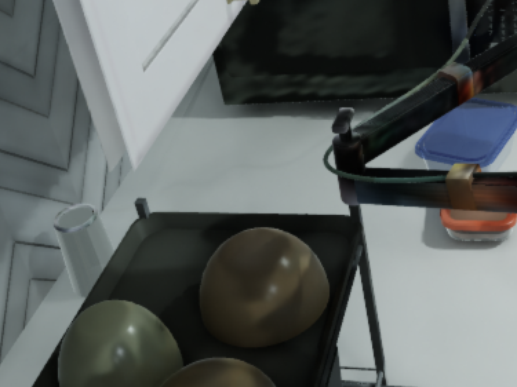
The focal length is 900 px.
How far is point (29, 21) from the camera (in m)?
1.146
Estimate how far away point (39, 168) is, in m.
1.164
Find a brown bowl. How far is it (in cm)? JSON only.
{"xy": [257, 274], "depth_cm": 72.0}
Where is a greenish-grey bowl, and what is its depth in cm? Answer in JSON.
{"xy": [126, 353], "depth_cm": 66.9}
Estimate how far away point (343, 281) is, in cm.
76.4
